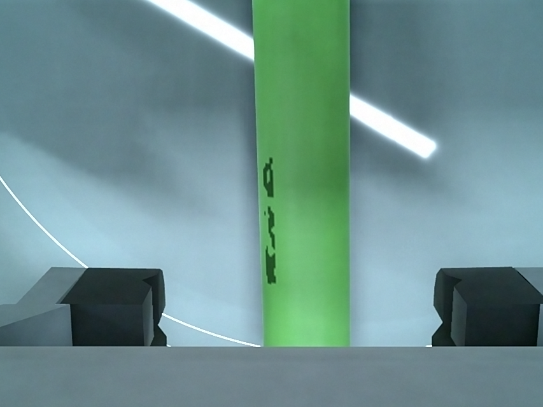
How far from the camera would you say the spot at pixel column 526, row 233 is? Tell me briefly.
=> It's roughly 150 mm from the lens.
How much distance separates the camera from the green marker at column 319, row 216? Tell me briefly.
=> Approximately 122 mm.
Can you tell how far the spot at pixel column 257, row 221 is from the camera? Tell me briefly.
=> 149 mm.
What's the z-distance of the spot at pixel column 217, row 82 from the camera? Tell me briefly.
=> Approximately 139 mm.
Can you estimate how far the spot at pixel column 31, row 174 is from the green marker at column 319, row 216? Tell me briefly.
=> Best guess: 58 mm.
